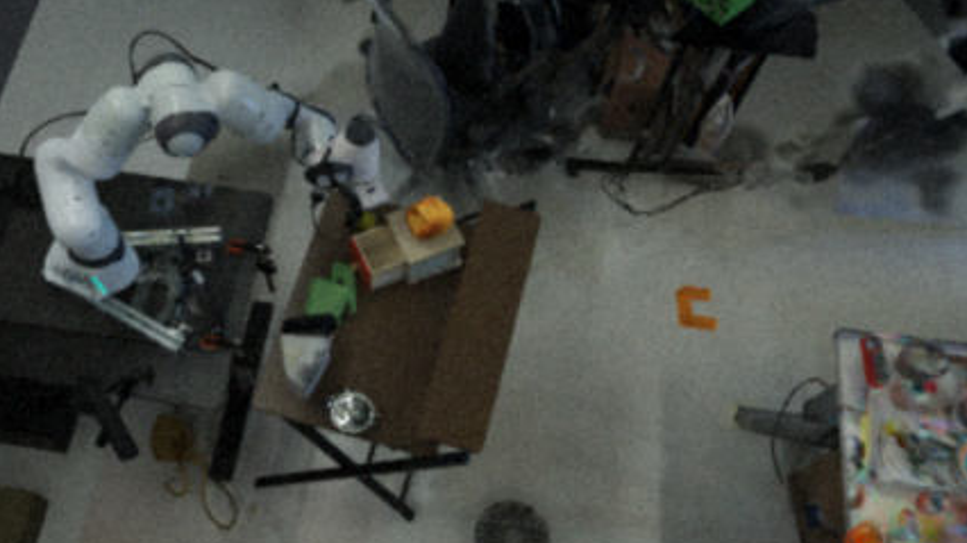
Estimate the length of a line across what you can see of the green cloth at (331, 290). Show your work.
True span ≈ 11.8 cm
Opposite edges: (308, 286), (356, 296)
Apparent span = √((356 − 308)² + (296 − 286)²) = 49 px
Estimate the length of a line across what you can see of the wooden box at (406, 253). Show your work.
True span ≈ 18.3 cm
Opposite edges: (392, 212), (417, 281)
Apparent span = √((417 − 392)² + (281 − 212)²) = 73 px
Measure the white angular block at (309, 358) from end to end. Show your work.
True span ≈ 18.5 cm
Opposite edges: (309, 315), (309, 395)
Apparent span = 395 − 315 = 80 px
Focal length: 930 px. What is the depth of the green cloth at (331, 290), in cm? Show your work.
Depth = focal length × true span ÷ apparent span = 930 × 11.8 ÷ 49 = 224.0 cm
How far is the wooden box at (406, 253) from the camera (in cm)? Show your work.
Depth = focal length × true span ÷ apparent span = 930 × 18.3 ÷ 73 = 233.1 cm
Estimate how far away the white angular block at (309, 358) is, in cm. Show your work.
Depth = focal length × true span ÷ apparent span = 930 × 18.5 ÷ 80 = 215.1 cm
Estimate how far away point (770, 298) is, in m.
3.11
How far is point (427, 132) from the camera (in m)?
2.68
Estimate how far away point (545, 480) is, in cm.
284.8
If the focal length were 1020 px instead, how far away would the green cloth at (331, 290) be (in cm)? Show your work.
Depth = focal length × true span ÷ apparent span = 1020 × 11.8 ÷ 49 = 245.6 cm
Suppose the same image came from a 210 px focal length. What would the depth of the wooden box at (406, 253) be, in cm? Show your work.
Depth = focal length × true span ÷ apparent span = 210 × 18.3 ÷ 73 = 52.6 cm
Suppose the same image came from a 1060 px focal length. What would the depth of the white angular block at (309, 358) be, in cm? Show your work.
Depth = focal length × true span ÷ apparent span = 1060 × 18.5 ÷ 80 = 245.1 cm
